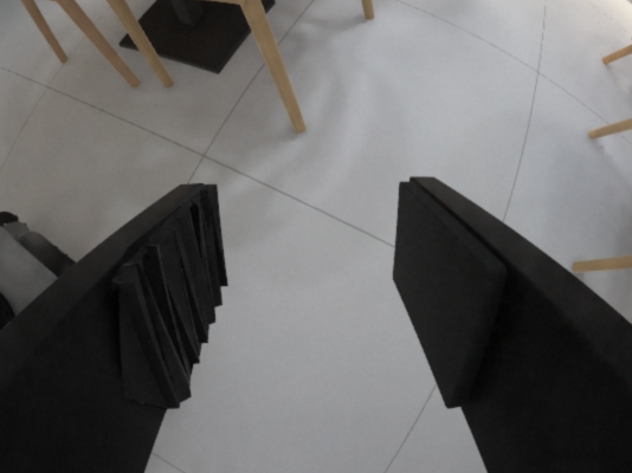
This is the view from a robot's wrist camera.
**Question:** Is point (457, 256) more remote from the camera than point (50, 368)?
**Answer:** Yep.

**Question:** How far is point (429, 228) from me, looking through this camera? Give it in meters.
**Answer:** 0.060 metres.

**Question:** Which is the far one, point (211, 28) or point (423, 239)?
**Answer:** Point (211, 28).

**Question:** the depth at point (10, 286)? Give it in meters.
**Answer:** 0.479 metres.

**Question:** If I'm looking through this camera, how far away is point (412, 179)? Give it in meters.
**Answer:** 0.078 metres.

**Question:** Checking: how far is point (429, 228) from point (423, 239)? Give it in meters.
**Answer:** 0.004 metres.

